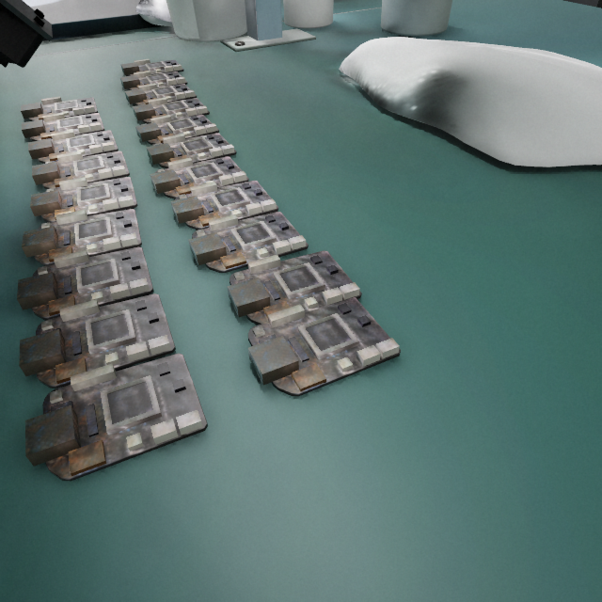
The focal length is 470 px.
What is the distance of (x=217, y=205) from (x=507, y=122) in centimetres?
19.4

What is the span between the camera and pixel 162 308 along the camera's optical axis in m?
0.207

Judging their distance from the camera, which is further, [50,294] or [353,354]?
[50,294]

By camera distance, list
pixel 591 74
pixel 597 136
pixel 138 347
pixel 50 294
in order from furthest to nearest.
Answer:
pixel 591 74 > pixel 597 136 > pixel 50 294 > pixel 138 347

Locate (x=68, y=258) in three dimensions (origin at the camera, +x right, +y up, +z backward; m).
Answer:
(-0.112, 0.021, -0.229)

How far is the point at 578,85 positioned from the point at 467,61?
3.13 inches

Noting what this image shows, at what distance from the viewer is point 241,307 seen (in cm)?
19.8

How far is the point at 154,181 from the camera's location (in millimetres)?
280

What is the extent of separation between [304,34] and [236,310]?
47.2 cm

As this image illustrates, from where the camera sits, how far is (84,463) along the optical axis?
0.494 feet

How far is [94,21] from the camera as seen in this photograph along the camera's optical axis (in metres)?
0.561

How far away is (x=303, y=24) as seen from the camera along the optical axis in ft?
1.900

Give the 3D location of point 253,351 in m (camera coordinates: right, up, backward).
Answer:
(-0.018, -0.019, -0.179)

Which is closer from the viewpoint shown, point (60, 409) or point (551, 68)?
point (60, 409)

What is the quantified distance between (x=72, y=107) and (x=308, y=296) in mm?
298

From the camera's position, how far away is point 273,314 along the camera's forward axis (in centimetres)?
19.7

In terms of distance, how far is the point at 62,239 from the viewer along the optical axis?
247 mm
